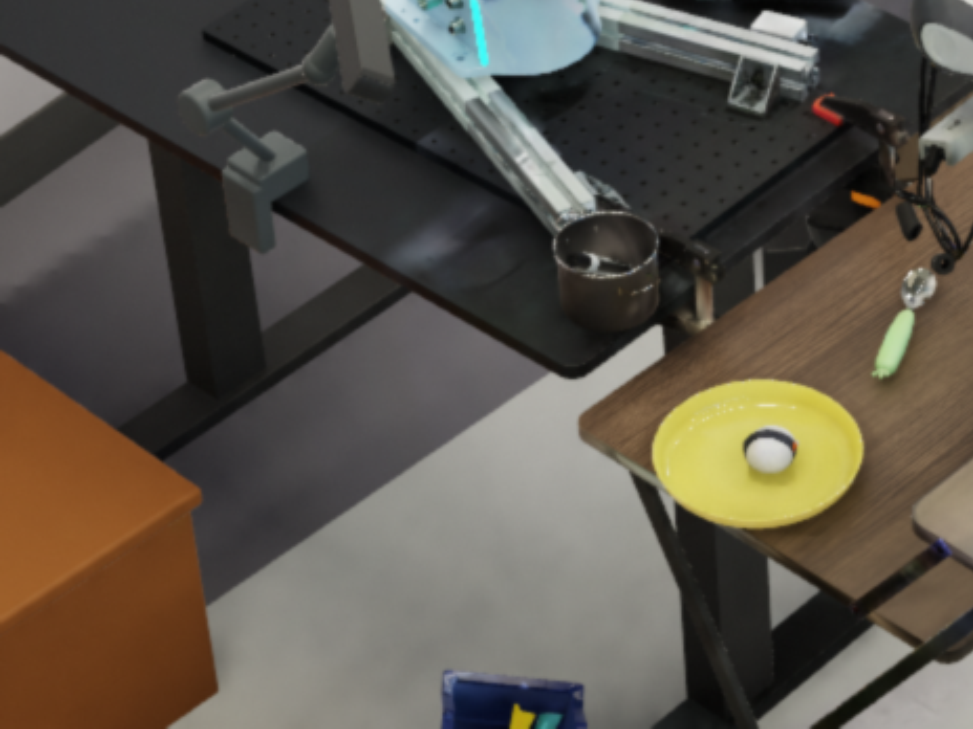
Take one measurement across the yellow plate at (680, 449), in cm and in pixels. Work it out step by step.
True span: about 18.3 cm
Opposite edges: (652, 453), (861, 453)
Span in the image = 861 - 652 = 209 px
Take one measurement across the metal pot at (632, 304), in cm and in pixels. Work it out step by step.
True span: about 11.4 cm
Opposite edges: (607, 212), (607, 333)
Span in the image = 333 - 212 = 121 px
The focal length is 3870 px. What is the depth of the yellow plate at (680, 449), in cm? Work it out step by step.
Depth = focal length * true span / span in the image = 3870 * 18.3 / 209 = 338.9 cm
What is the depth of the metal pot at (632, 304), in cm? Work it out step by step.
Depth = focal length * true span / span in the image = 3870 * 11.4 / 121 = 364.6 cm
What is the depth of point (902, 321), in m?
3.52
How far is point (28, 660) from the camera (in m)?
3.92
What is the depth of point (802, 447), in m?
3.40
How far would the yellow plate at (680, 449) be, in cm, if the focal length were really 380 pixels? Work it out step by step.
Depth = focal length * true span / span in the image = 380 * 18.3 / 209 = 33.3 cm
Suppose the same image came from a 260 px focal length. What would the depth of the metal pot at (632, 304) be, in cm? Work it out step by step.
Depth = focal length * true span / span in the image = 260 * 11.4 / 121 = 24.5 cm
